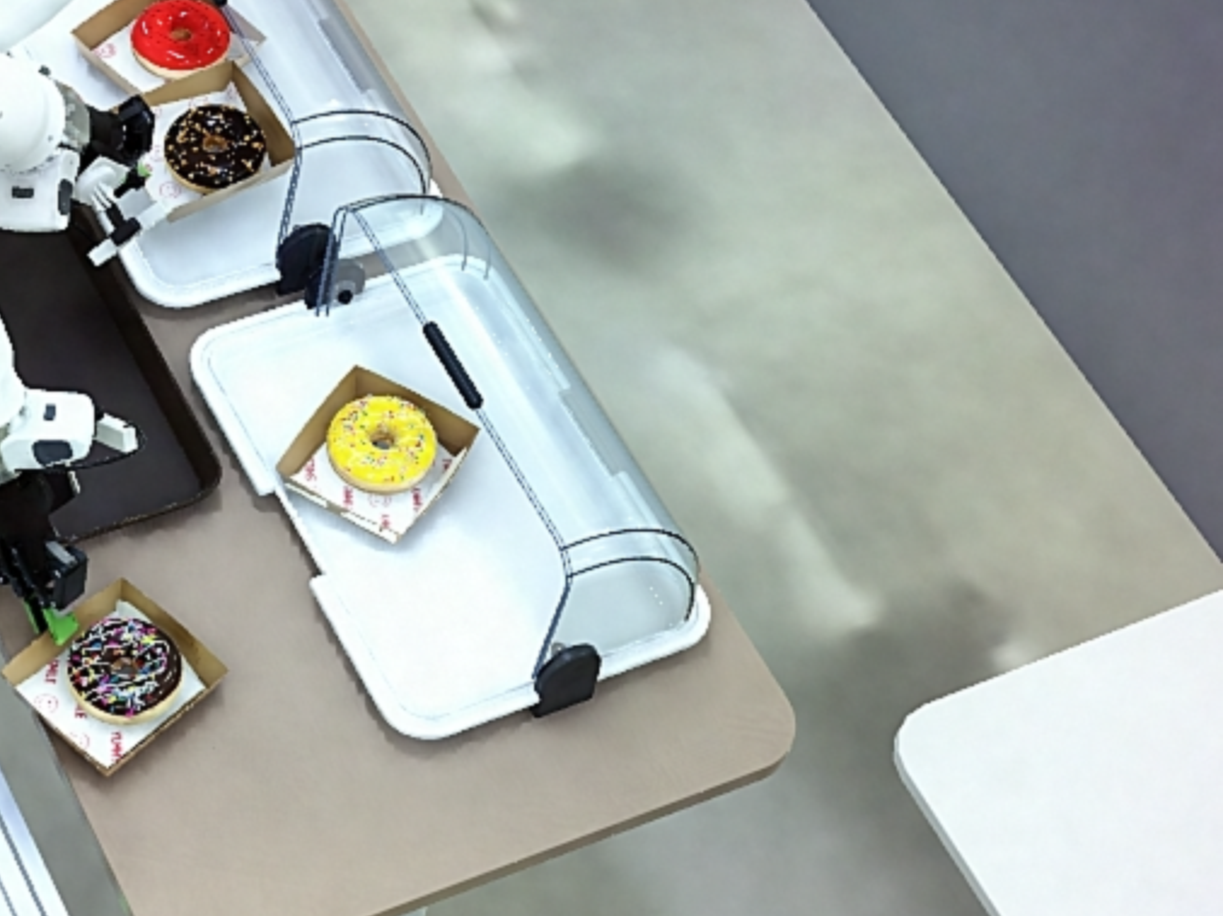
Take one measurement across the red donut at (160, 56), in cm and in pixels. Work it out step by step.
True size ≈ 9.5 cm
Edges: (133, 53), (224, 19)
Size in the image = sqrt((224 - 133)^2 + (53 - 19)^2) = 97 px
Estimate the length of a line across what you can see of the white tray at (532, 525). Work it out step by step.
True size ≈ 46.8 cm
Edges: (326, 254), (578, 703)
Size in the image = sqrt((578 - 326)^2 + (703 - 254)^2) = 515 px
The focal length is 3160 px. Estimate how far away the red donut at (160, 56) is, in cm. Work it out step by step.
Distance from the camera = focal length * true size / size in the image = 3160 * 9.5 / 97 = 309.5 cm
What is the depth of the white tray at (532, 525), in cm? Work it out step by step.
Distance from the camera = focal length * true size / size in the image = 3160 * 46.8 / 515 = 287.2 cm
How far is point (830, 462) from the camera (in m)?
3.989
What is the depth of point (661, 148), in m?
4.289
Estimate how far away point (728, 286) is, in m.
4.151
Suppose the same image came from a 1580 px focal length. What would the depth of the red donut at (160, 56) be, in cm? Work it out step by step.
Distance from the camera = focal length * true size / size in the image = 1580 * 9.5 / 97 = 154.7 cm
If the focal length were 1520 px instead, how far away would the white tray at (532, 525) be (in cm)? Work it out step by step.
Distance from the camera = focal length * true size / size in the image = 1520 * 46.8 / 515 = 138.1 cm
